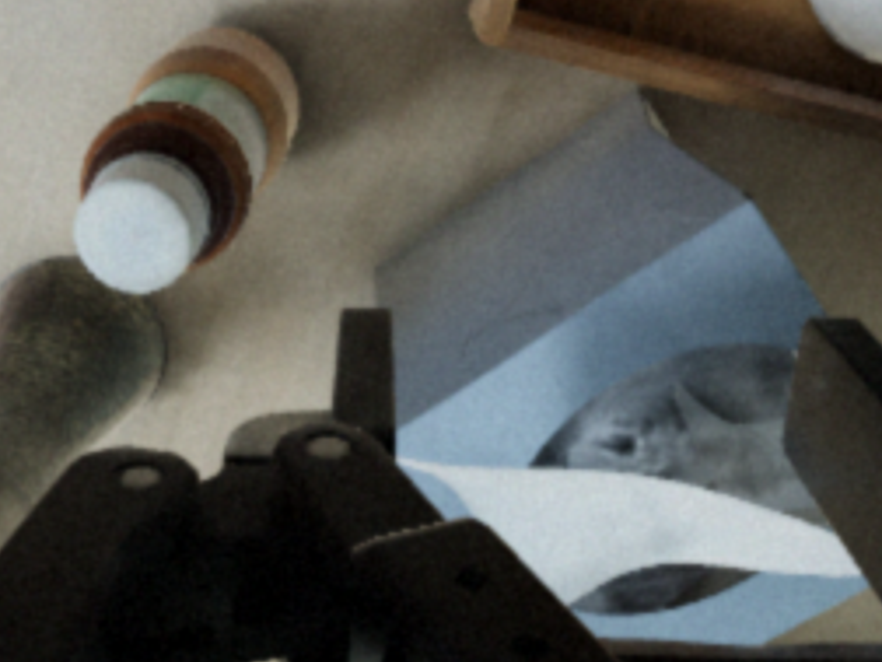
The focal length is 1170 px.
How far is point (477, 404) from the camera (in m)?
0.294
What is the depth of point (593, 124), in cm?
39.2
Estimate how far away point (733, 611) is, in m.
0.315
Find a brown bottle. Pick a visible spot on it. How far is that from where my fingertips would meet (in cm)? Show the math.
Where the fingertips would meet: pixel (582, 363), depth ~ 17.0 cm
Brown bottle: pixel (250, 110), depth ~ 33.6 cm
Forward = object depth - fingertip depth = 33.6 - 17.0 = 16.6 cm
Right of the fingertips ~ -6.2 cm
Down from the fingertips ~ -6.7 cm
Straight-line distance = sqrt(forward**2 + right**2 + down**2) = sqrt(16.6**2 + (-6.2)**2 + (-6.7)**2) = 18.9 cm
